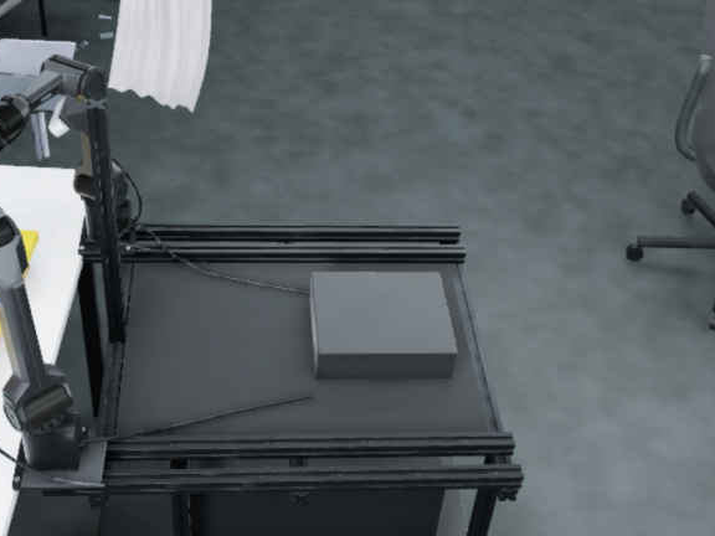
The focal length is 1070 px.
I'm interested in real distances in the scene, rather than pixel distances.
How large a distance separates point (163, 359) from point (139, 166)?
72.05 inches

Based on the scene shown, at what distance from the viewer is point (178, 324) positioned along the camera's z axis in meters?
2.078

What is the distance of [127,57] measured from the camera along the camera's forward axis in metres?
3.198

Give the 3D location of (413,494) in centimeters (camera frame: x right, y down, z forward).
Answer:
(11.0, 44.3, 208.7)

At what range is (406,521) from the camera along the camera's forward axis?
84.36 inches

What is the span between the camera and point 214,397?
194.0cm

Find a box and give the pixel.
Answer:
(410, 338)

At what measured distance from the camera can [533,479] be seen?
2.793 meters

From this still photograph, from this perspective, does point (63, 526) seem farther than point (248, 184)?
No

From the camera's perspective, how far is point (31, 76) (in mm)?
3483

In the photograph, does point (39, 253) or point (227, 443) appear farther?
point (39, 253)

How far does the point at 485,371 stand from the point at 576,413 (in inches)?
40.05

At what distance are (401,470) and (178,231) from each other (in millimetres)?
765

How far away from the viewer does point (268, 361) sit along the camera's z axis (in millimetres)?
2020

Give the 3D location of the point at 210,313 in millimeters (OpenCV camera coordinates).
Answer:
(-292, 90, 2109)

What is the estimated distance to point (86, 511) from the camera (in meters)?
2.601

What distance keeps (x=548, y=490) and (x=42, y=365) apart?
1558 mm

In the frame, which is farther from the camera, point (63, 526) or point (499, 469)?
point (63, 526)
